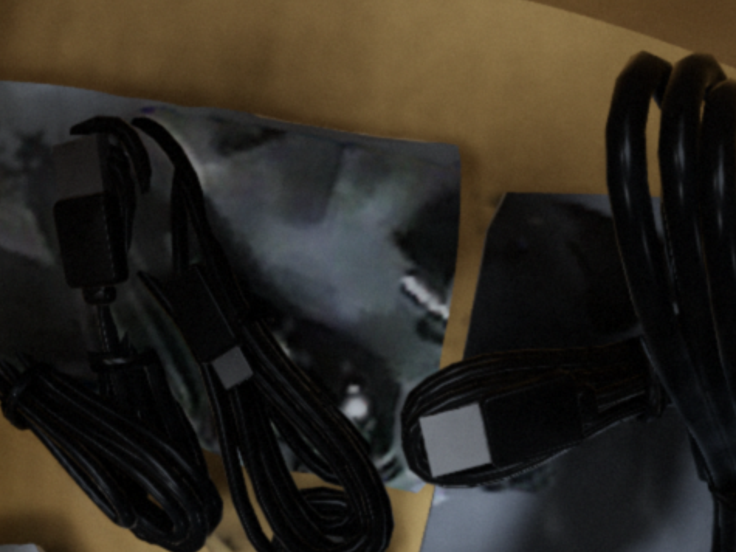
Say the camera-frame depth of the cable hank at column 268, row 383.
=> 118 millimetres
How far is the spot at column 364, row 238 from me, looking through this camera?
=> 124 millimetres
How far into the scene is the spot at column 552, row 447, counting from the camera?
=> 114 millimetres
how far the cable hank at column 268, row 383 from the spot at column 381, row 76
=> 68 millimetres
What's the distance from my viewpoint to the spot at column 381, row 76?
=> 131 millimetres
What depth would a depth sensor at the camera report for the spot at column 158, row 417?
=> 130 millimetres
